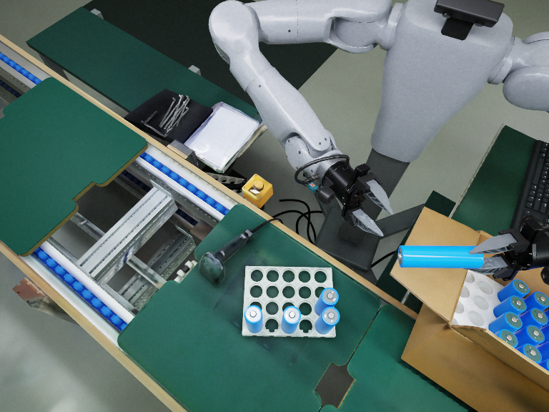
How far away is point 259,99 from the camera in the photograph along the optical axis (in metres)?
0.807

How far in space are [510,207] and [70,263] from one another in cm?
132.7

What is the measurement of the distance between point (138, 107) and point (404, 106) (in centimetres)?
89.6

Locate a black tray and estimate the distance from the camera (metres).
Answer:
(180, 121), 1.269 metres

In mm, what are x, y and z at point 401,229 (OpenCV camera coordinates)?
(621, 117, 1803)

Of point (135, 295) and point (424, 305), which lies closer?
point (424, 305)

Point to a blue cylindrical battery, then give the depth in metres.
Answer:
[413,260], 0.651 metres

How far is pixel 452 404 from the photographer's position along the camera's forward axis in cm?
86.5

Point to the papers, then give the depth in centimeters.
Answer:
(209, 145), 123.3 centimeters

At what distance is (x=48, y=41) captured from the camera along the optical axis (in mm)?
1493

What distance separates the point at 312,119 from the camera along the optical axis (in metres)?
0.798

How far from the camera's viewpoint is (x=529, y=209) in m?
1.132

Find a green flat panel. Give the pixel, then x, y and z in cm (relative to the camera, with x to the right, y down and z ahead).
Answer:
[47,154], at (-71.8, -16.4, 116.6)

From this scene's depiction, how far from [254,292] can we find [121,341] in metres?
0.347

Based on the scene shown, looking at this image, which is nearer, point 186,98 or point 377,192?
point 377,192

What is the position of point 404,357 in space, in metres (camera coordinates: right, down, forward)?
(0.303, 0.352, 0.857)

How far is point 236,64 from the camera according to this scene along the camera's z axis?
796 mm

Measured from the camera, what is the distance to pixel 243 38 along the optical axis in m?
0.773

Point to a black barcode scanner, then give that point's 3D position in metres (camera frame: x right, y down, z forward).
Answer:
(214,265), at (-0.151, 0.149, 0.933)

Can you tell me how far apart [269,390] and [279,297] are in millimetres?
217

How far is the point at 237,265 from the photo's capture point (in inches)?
39.73

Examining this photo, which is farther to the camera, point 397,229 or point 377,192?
point 397,229
